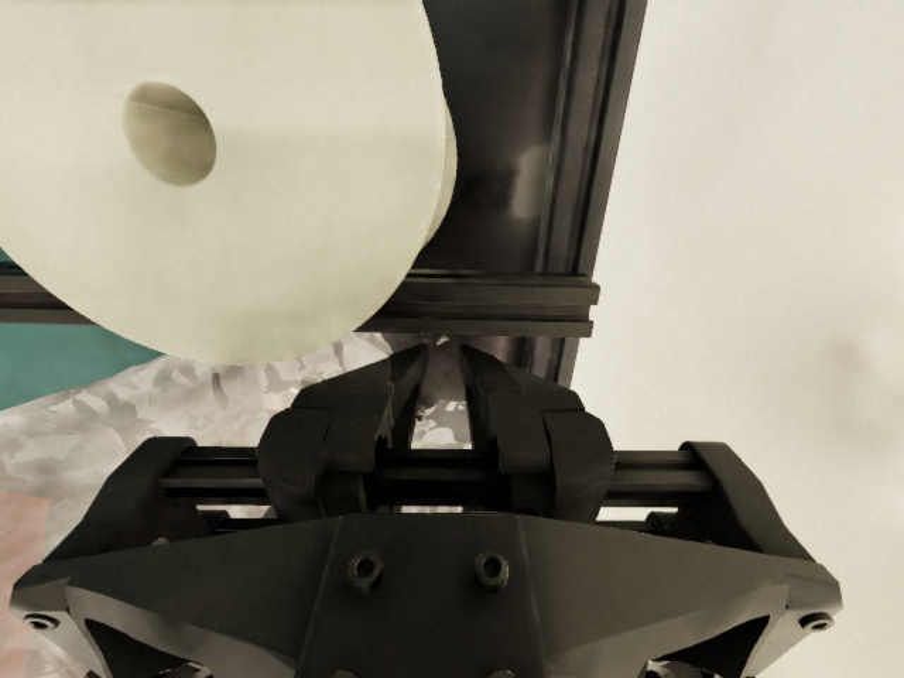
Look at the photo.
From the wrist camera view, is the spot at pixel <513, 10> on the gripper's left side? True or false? false
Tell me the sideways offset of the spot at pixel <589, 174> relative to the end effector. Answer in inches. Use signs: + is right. +2.2
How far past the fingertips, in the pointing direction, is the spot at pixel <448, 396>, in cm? 1.0
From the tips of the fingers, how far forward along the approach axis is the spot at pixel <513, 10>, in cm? 2.9
